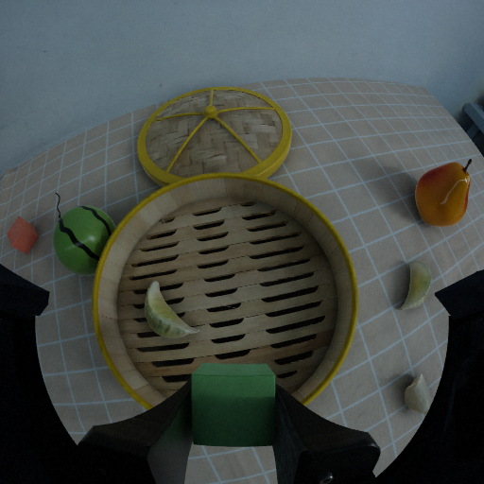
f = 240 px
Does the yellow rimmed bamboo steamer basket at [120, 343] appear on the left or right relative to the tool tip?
left
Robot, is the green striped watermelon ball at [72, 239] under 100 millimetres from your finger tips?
no
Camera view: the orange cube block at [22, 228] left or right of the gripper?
left
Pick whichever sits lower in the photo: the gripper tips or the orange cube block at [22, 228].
the gripper tips
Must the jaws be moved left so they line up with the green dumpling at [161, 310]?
yes
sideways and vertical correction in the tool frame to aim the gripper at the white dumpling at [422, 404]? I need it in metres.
right: 0.193 metres, down: 0.091 metres
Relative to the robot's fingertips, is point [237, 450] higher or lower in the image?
lower
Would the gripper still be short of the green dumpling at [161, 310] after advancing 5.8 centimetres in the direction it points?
yes
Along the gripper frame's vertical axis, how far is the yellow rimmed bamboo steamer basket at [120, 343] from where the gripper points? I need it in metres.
down: 0.013 metres
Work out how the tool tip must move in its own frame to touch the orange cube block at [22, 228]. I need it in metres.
left: 0.301 metres, up: 0.099 metres, forward: 0.121 metres
